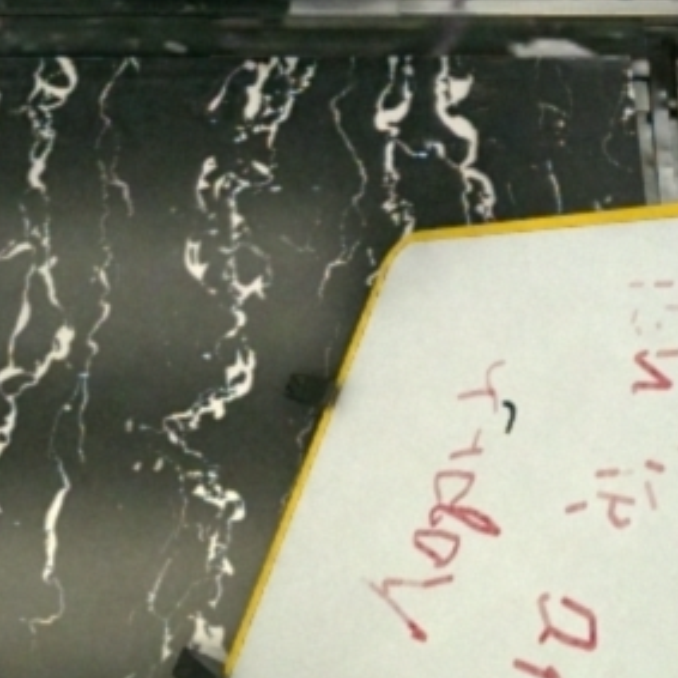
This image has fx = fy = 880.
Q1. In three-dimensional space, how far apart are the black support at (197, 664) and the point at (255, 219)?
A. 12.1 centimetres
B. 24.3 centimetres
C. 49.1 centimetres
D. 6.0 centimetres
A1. B

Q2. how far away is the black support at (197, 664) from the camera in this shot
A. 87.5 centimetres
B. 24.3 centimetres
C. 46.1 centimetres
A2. C

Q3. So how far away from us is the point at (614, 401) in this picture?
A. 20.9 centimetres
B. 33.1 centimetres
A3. B

